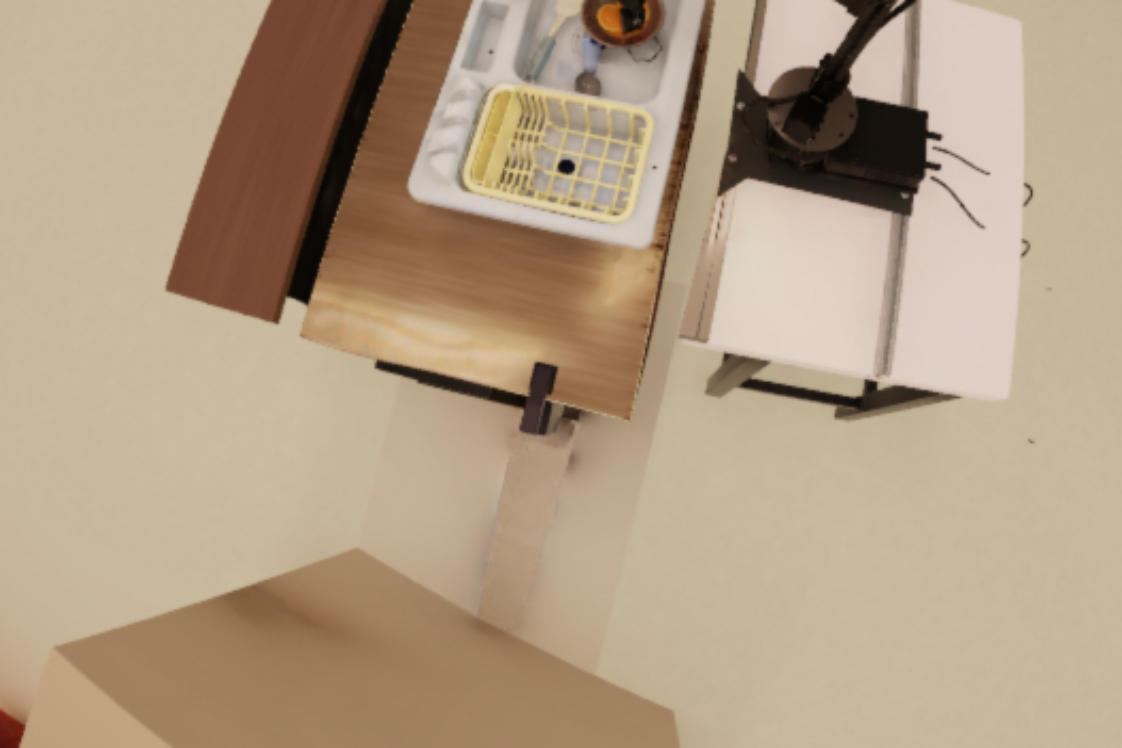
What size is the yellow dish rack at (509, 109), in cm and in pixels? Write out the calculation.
True span ~ 18.9 cm
Opposite edges: (474, 133), (644, 169)
Apparent span = sqrt((644 - 474)**2 + (169 - 133)**2) = 174 px
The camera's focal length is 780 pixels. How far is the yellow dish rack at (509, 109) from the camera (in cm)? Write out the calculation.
Depth = focal length * true span / apparent span = 780 * 18.9 / 174 = 84.7 cm
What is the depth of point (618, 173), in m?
0.869
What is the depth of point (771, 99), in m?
0.829
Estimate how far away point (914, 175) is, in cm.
85.2
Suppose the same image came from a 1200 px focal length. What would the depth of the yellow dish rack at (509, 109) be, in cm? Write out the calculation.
Depth = focal length * true span / apparent span = 1200 * 18.9 / 174 = 130.3 cm
